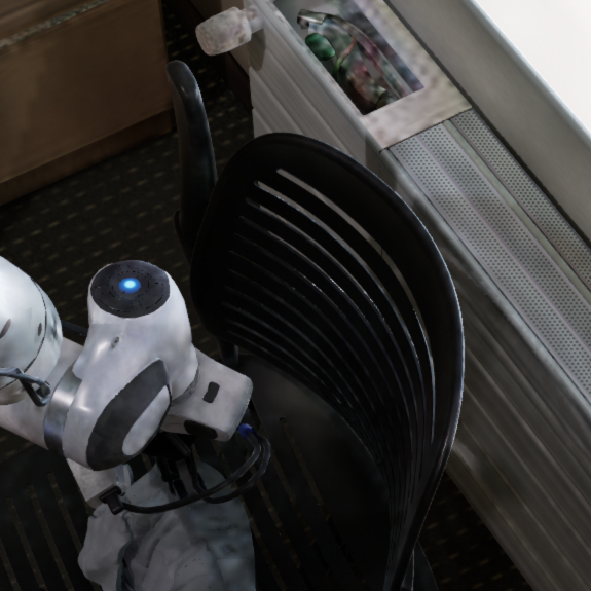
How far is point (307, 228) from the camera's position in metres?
2.497

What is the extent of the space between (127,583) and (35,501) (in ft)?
2.151

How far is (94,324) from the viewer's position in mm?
2254

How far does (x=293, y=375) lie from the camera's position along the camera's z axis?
268.8 centimetres

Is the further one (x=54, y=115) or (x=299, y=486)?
(x=54, y=115)

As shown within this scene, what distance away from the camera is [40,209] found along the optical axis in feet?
11.674

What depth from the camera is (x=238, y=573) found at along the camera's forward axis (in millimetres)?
2527

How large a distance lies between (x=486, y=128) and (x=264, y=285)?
0.370 m

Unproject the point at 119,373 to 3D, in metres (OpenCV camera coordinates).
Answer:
(-0.152, 0.067, 2.246)

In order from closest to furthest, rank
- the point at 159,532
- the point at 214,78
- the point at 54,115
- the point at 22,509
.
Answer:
1. the point at 159,532
2. the point at 22,509
3. the point at 54,115
4. the point at 214,78

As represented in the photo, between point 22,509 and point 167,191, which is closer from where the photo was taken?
point 22,509

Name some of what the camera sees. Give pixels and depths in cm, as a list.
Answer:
- black chair [354,366]: 252.8 cm
- whitish rounded cylinder [232,24]: 294.7 cm

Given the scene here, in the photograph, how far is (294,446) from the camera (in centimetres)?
330.3

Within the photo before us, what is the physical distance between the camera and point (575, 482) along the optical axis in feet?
8.863

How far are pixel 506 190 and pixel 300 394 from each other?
0.308 m

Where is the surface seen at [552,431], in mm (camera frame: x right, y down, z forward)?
(266, 140, 2696)

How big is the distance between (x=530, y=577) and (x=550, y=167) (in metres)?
0.505

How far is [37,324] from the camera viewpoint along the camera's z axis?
201.8cm
